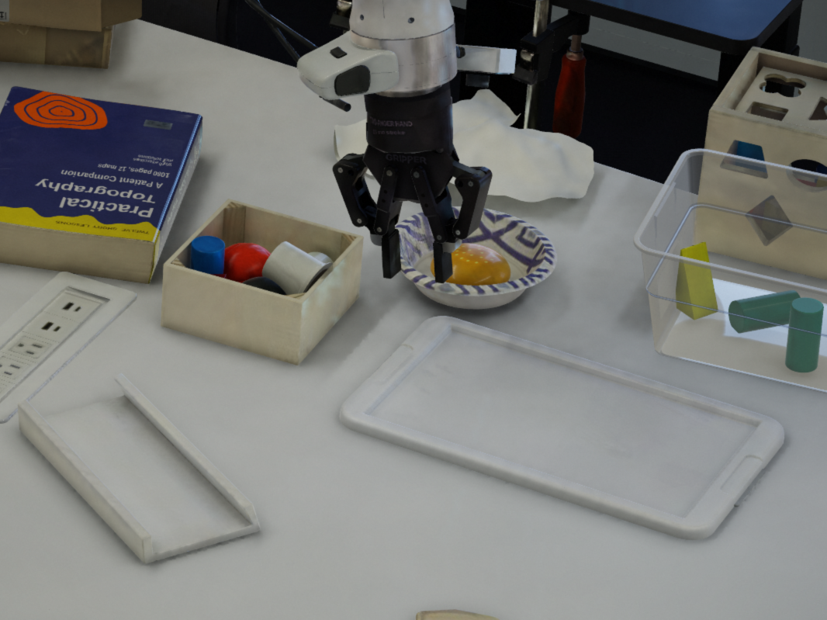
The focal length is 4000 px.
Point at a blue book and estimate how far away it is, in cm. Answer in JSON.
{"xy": [16, 207], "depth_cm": 355.7}
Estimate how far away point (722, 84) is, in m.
4.759
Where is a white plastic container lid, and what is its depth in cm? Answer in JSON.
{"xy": [655, 460], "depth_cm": 334.1}
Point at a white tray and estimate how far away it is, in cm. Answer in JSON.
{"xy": [92, 455], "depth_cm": 329.1}
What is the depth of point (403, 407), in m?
3.386
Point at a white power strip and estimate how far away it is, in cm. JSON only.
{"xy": [70, 320], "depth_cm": 348.2}
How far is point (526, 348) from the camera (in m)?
3.472
